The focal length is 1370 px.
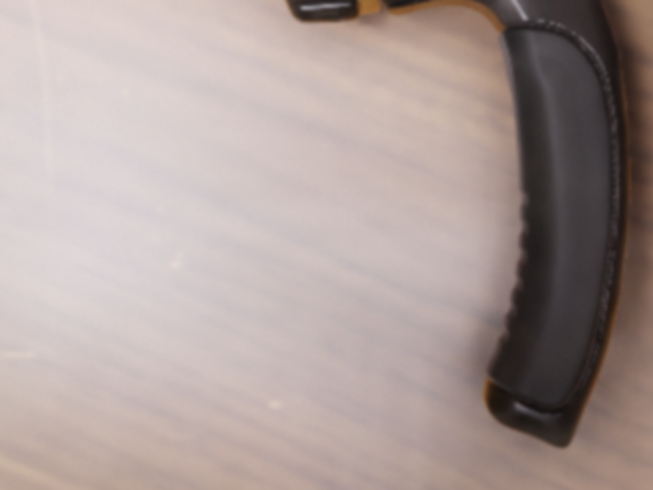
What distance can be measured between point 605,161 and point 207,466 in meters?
0.098

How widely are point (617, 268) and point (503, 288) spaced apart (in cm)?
2.9

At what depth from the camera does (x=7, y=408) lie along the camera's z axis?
10.68 inches

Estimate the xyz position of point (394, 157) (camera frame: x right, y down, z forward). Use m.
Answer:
(0.013, -0.017, 0.265)

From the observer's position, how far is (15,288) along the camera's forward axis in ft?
0.884

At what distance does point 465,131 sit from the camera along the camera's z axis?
0.865 ft

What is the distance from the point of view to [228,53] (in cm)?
26.4

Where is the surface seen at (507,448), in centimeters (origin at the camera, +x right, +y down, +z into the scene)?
(3.5, 3.9, 26.9)

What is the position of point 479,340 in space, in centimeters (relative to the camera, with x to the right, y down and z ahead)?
(3.0, 1.8, 26.7)

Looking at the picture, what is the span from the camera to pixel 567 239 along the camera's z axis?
24.1 centimetres

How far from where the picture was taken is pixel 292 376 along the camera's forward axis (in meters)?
0.269

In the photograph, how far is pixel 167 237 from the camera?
0.267m

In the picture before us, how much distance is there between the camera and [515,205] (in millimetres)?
265

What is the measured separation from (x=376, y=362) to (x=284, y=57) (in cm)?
6.2

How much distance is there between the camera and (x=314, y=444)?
0.270m
